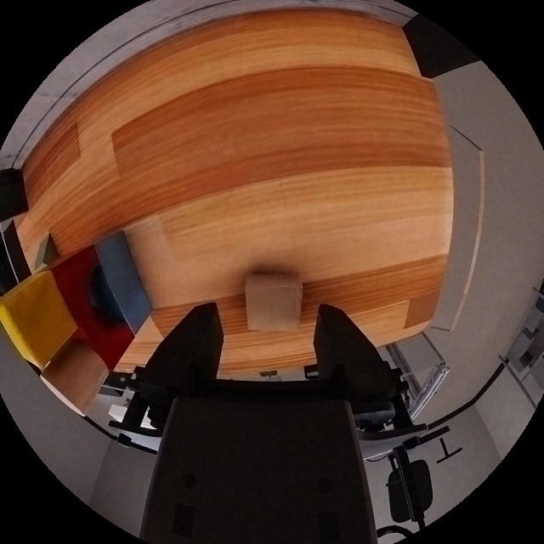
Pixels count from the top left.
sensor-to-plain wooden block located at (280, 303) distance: 107 mm.
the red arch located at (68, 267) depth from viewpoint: 58 mm.
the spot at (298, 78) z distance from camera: 69 mm.
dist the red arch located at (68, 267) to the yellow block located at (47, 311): 23 mm.
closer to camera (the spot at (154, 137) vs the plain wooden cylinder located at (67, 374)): The plain wooden cylinder located at (67, 374).
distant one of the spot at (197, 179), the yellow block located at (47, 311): The spot at (197, 179).
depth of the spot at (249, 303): 108 mm.
